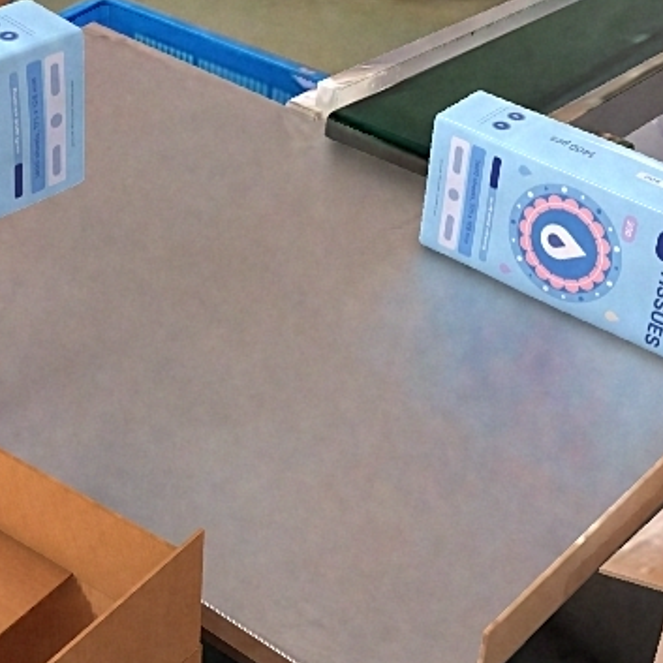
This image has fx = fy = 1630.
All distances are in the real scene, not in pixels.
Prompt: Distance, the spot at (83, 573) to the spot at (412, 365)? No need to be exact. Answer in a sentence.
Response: The estimated distance from the spot at (412, 365) to the spot at (83, 573) is 0.4 metres.

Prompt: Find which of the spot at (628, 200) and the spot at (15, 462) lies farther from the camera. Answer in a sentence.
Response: When the spot at (628, 200) and the spot at (15, 462) are compared by camera distance, the farther is the spot at (628, 200).

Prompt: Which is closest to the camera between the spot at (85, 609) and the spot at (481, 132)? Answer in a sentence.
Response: In the depth comparison of the spot at (85, 609) and the spot at (481, 132), the closer one is the spot at (85, 609).

